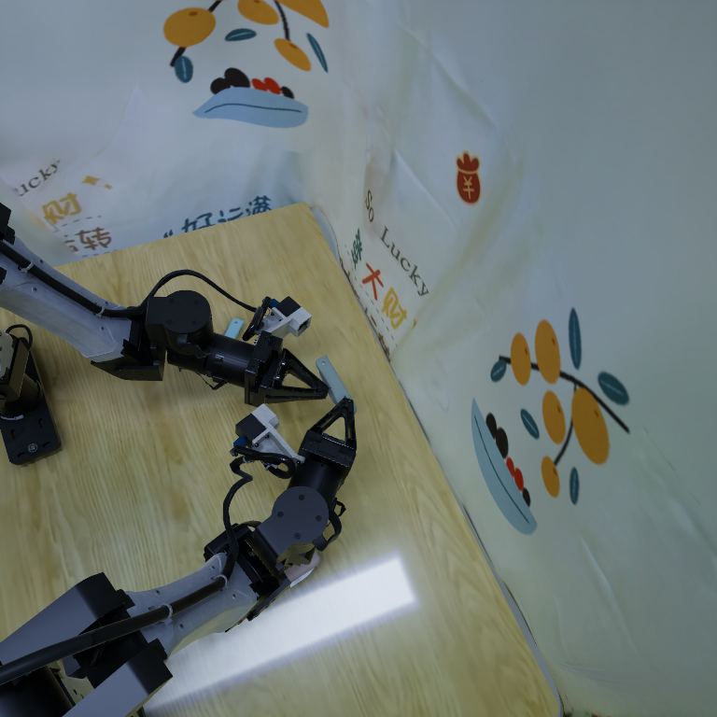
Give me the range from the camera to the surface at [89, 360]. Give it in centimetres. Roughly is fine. 91 cm
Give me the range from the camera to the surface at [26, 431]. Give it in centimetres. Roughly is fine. 83 cm
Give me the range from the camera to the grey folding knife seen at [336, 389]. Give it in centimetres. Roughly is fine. 74 cm
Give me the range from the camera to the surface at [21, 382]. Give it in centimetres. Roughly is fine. 76 cm
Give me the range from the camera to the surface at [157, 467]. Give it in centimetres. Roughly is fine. 85 cm
